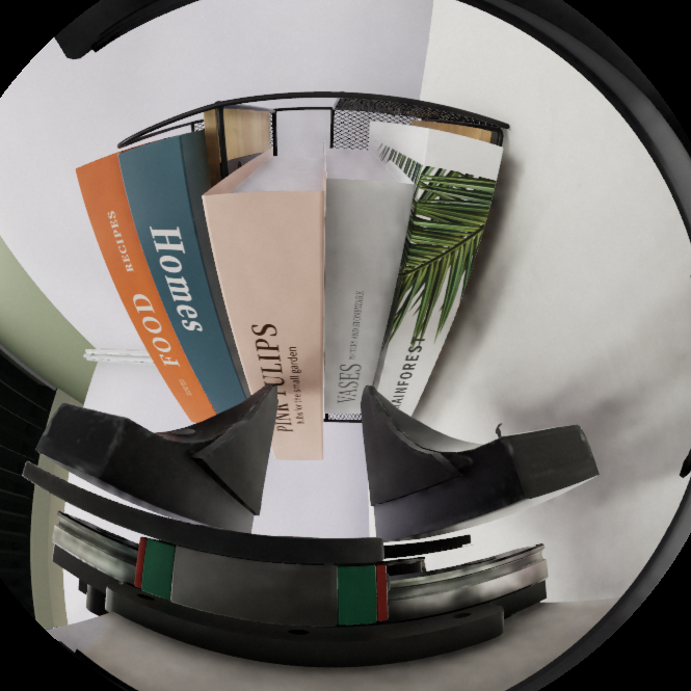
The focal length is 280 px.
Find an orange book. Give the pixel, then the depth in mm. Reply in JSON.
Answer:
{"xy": [105, 180], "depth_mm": 96}

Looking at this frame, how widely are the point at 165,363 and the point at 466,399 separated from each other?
24.0 cm

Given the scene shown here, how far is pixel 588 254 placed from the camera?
0.258ft

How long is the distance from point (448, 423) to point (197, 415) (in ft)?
0.80

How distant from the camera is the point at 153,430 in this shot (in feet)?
2.14

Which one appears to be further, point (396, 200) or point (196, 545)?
point (396, 200)

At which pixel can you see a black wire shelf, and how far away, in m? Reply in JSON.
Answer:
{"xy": [228, 151], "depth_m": 0.131}

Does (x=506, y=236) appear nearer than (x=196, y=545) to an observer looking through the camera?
No

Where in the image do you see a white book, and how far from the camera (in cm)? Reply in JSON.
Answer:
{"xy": [454, 182], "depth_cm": 11.2}

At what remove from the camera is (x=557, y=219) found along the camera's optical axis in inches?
3.66

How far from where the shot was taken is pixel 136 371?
74.0 centimetres

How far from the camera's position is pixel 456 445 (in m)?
0.07

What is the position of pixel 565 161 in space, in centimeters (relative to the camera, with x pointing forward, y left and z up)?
(7.7, -9.8, 7.8)

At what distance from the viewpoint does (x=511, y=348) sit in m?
0.14

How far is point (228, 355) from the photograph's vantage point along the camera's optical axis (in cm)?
19.6

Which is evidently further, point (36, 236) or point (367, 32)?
point (36, 236)

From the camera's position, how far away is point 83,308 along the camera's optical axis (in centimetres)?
54.8

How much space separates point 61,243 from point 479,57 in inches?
29.92

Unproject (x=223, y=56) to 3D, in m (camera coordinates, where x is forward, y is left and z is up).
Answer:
(0.185, 0.140, 0.346)

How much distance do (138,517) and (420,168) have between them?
0.15m
